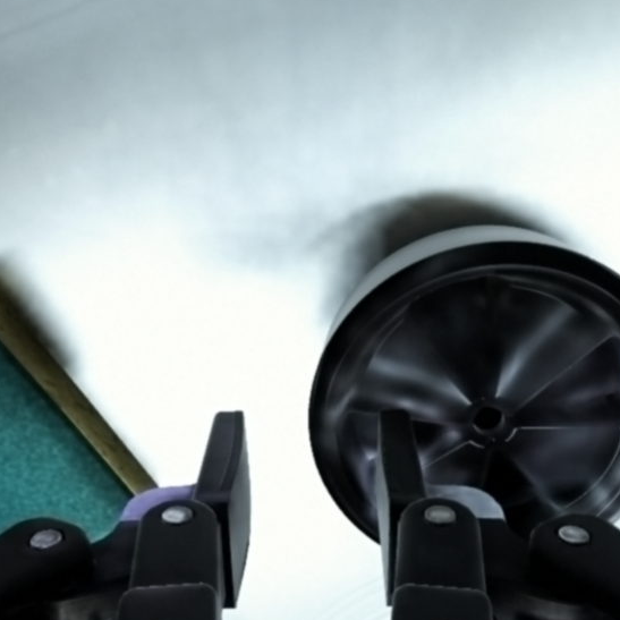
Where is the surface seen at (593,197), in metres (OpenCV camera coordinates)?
(0.070, -0.028, 0.187)

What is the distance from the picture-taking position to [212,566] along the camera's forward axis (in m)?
0.104

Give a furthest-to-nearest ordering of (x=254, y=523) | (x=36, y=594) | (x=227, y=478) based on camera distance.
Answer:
(x=254, y=523) > (x=227, y=478) > (x=36, y=594)

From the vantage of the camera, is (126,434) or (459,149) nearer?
(459,149)

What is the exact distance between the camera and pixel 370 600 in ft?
0.751

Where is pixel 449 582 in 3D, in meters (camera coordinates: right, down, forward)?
(0.019, 0.036, 0.099)

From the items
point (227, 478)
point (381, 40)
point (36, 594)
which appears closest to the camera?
point (36, 594)

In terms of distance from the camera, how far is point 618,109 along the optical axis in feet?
0.592

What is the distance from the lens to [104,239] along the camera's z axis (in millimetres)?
197

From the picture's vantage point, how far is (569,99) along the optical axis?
0.592 ft

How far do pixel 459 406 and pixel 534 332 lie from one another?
0.024 meters

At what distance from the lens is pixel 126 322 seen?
204 mm

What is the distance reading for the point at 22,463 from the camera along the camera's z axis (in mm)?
199

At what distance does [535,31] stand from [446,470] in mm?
106

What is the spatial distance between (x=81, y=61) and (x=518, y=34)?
0.103m

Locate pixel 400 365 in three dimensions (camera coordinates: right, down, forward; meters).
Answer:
(0.021, 0.013, 0.177)

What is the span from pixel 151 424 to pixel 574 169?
5.16 inches

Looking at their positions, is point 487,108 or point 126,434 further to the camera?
point 126,434

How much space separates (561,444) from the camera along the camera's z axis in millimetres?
181

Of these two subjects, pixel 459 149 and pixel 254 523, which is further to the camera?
pixel 254 523

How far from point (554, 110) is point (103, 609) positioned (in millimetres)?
146

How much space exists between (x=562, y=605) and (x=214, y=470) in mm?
60

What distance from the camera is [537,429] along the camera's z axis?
179mm
